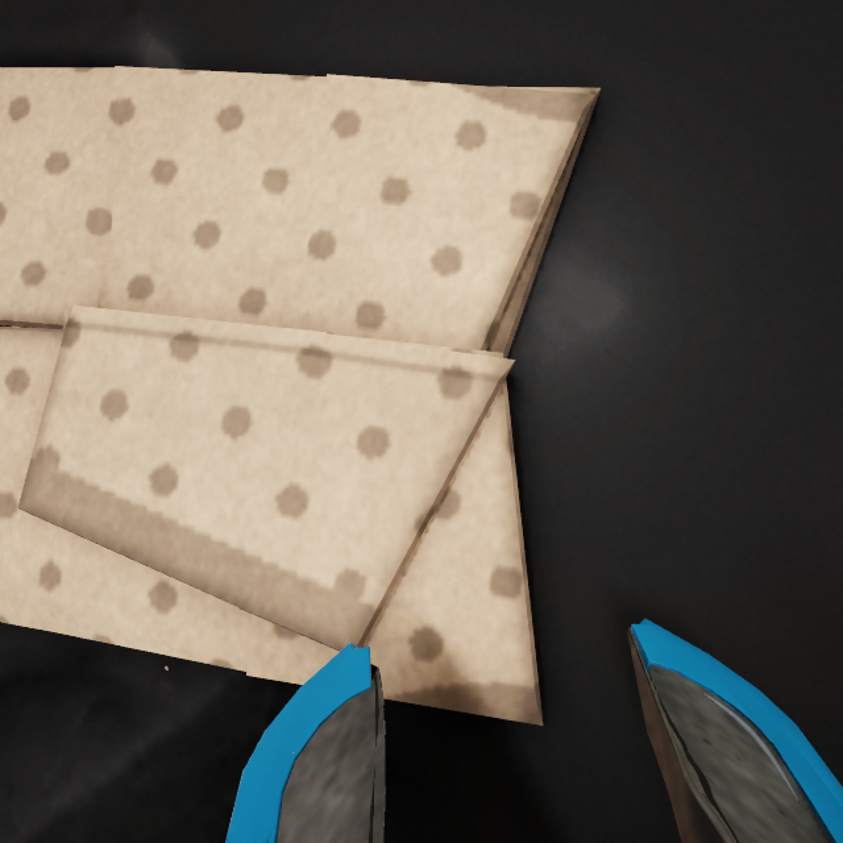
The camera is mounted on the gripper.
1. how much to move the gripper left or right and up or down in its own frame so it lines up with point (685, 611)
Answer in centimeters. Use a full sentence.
Aligning the claw with point (685, 611) in the tool frame takes 5.3cm to the right and 1.8cm down.
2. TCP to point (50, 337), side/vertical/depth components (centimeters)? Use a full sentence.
Using the gripper's own axes, the move from the fingertips to point (50, 337) is 12.1cm to the left, 3.8cm up and 7.7cm forward.
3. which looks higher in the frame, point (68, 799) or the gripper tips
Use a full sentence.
The gripper tips are higher in the frame.
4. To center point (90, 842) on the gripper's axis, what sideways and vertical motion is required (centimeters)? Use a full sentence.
You point straight at point (90, 842) after moving 11.0cm to the left and 9.0cm down.
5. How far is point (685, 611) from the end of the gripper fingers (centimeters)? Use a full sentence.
From the end effector fingertips to point (685, 611) it is 6.2cm.
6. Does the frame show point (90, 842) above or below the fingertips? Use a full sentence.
Point (90, 842) appears below the fingertips in the frame.
